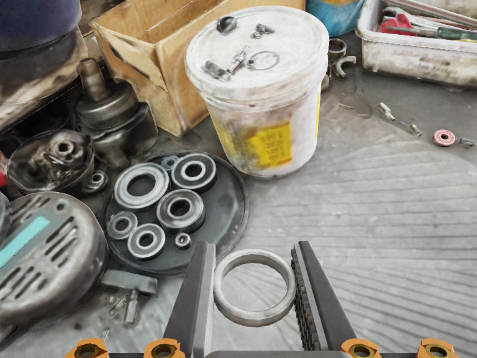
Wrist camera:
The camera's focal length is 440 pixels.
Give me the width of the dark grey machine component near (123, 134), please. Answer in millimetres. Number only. 82
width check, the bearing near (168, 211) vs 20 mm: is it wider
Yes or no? Yes.
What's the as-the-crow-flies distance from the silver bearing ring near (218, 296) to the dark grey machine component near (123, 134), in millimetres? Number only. 275
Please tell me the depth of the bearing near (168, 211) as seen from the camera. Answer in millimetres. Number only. 365
